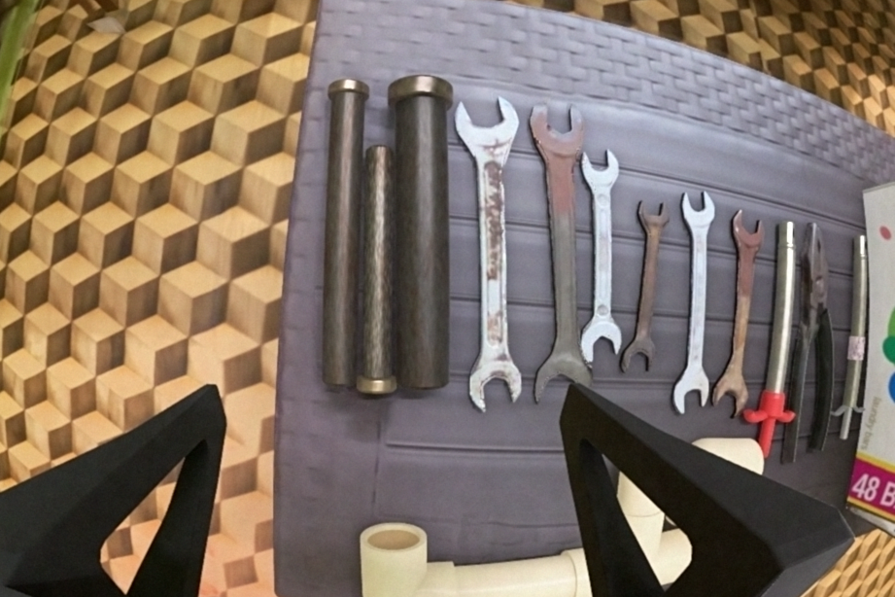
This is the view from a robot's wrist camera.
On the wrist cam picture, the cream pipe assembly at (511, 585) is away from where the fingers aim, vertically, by 19 cm down.
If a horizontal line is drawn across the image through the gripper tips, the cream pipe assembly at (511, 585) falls below it.
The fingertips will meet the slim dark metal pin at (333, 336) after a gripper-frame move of 3 cm to the left, 7 cm down and 13 cm forward.
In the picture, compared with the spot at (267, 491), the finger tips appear higher.
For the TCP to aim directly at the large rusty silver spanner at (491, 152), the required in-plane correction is 6 cm to the right and 2 cm up.
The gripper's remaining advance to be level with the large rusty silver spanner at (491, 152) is 19 cm.
